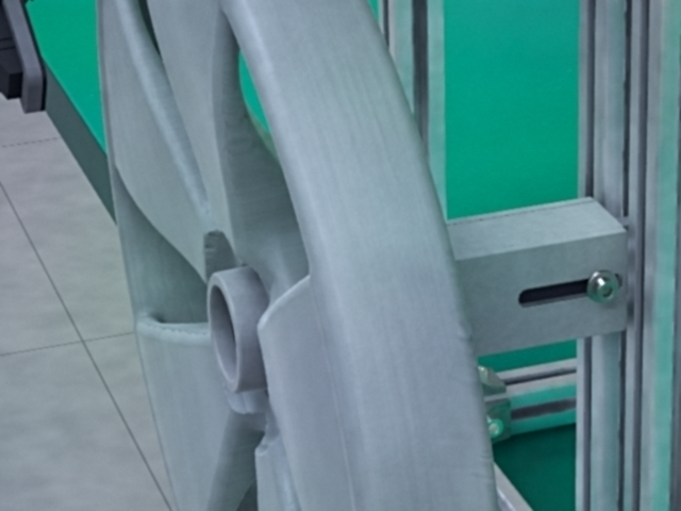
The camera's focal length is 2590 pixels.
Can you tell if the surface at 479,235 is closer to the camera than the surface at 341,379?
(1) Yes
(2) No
(2) No
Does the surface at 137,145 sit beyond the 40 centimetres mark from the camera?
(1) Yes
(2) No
(1) Yes
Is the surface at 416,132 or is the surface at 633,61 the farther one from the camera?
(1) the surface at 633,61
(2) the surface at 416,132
(1) the surface at 633,61
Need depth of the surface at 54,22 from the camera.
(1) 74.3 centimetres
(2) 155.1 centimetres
(2) 155.1 centimetres
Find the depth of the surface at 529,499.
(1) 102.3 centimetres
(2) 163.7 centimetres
(1) 102.3 centimetres
